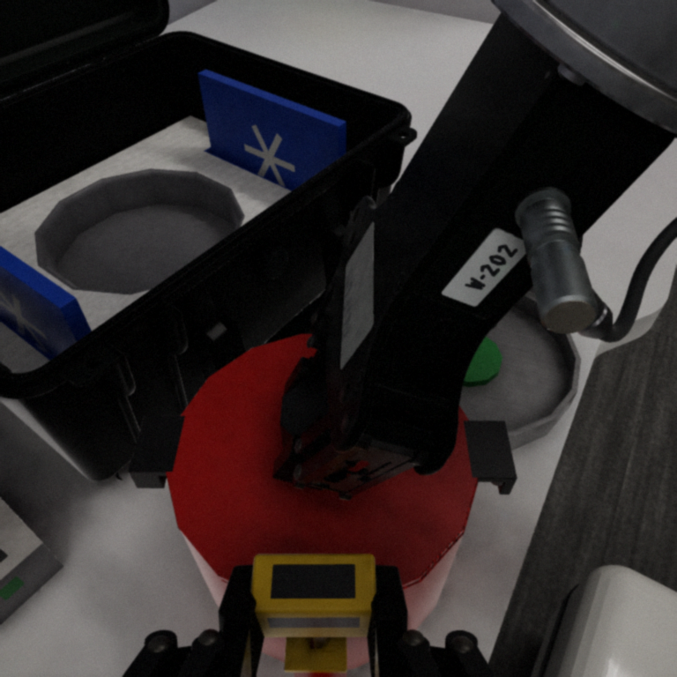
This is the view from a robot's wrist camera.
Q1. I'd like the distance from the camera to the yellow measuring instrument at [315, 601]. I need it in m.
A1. 0.135

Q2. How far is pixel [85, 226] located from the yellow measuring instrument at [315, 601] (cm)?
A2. 35.3

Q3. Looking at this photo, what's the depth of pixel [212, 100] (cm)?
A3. 39.6

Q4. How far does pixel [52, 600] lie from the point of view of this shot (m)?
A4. 0.257

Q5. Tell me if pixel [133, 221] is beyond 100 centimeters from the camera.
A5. no

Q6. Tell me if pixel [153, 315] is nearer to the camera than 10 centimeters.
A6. no

